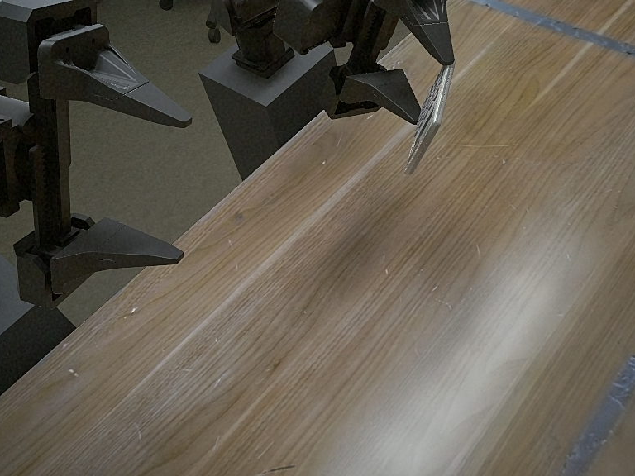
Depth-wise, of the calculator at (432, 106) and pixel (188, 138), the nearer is the calculator at (432, 106).
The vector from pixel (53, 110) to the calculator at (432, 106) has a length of twenty-five centimetres.
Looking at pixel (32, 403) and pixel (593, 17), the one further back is pixel (593, 17).
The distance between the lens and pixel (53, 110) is thirty-seven centimetres.
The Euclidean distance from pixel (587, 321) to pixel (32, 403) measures fifty-four centimetres.
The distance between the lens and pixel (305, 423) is fifty-eight centimetres.
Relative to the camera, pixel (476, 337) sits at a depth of sixty centimetres.
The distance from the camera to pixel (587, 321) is fifty-nine centimetres.
